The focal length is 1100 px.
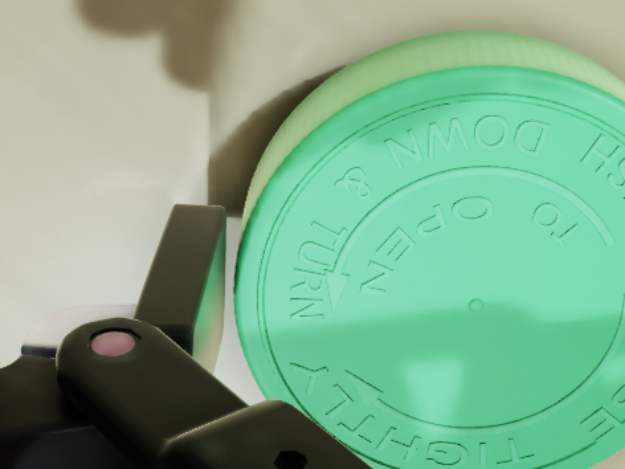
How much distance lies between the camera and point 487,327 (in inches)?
6.25

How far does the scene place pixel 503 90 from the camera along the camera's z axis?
144 mm

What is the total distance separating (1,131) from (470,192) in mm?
72

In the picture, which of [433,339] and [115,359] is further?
[433,339]

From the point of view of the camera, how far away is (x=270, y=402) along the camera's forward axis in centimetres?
9.8

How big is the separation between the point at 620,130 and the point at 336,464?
0.248 feet

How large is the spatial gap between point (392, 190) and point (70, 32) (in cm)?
5.3

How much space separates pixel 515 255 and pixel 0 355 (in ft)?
0.288

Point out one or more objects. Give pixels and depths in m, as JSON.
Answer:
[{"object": "green lid", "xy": [389, 278], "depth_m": 0.156}]

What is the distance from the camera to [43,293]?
0.179 m

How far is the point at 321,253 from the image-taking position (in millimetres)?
154

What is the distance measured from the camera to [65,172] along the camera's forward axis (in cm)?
17.0

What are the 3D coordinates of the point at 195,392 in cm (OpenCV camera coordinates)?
(-1.1, 1.5, 10.5)

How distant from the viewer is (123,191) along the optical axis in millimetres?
171

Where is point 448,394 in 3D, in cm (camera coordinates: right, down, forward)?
(2.0, 2.4, 16.4)

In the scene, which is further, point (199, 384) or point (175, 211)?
point (175, 211)

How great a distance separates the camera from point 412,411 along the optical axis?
16.5 centimetres
